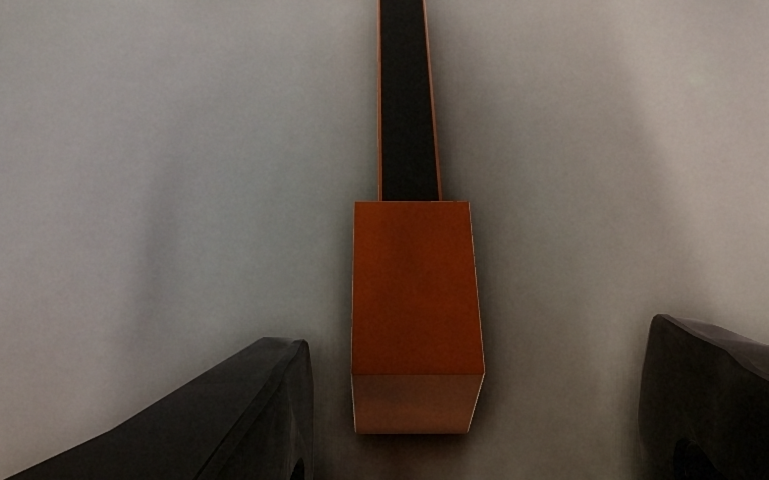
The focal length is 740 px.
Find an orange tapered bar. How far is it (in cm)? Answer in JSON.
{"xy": [410, 238], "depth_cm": 8.6}
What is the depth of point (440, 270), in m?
0.084
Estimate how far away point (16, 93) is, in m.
0.126
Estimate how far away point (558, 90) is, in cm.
12.7
